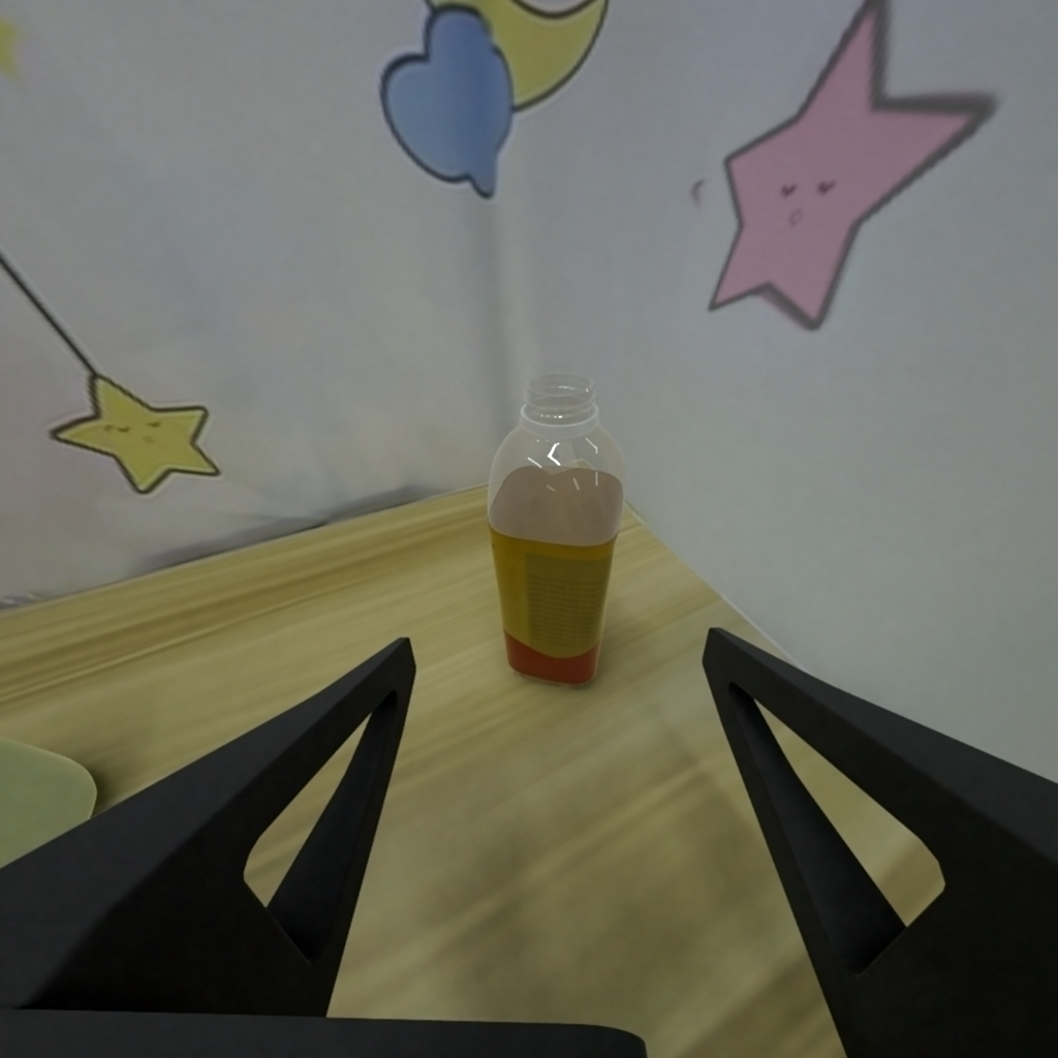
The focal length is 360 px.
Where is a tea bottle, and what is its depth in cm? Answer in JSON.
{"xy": [551, 607], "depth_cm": 16.8}
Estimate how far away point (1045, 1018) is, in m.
0.037
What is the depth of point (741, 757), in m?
0.088
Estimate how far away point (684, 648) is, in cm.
23.6
